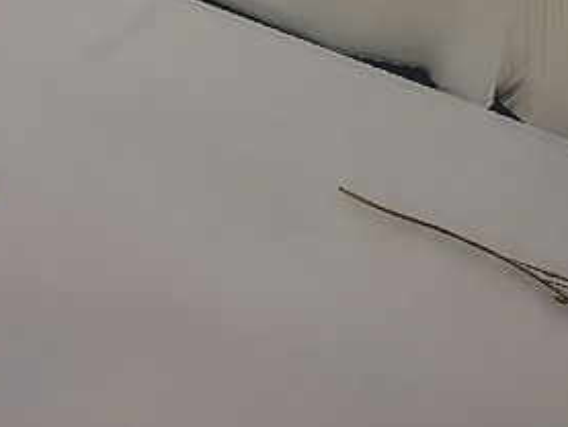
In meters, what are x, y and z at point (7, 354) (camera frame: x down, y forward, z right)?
(0.046, 0.604, -0.091)

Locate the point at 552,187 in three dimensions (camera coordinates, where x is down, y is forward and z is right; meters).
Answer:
(-0.010, 0.719, 0.104)

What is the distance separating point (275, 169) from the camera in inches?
27.71

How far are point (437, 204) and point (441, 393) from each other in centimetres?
10.3

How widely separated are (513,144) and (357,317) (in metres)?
0.132

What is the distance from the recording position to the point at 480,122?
0.748m

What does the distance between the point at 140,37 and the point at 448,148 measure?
0.137 meters

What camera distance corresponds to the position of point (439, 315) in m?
0.650

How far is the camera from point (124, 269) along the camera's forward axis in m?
0.645

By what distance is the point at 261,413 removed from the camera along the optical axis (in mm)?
599

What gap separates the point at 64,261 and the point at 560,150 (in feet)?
0.704

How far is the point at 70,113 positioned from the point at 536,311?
0.640 ft

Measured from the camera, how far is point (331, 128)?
0.730 metres

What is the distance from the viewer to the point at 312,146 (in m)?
0.719

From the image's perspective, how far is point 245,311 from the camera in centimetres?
63.7

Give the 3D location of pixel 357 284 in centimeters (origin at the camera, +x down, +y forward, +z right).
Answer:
(2.5, 65.7, 2.6)

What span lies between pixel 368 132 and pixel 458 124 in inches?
1.55

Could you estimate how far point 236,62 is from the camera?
0.758 m
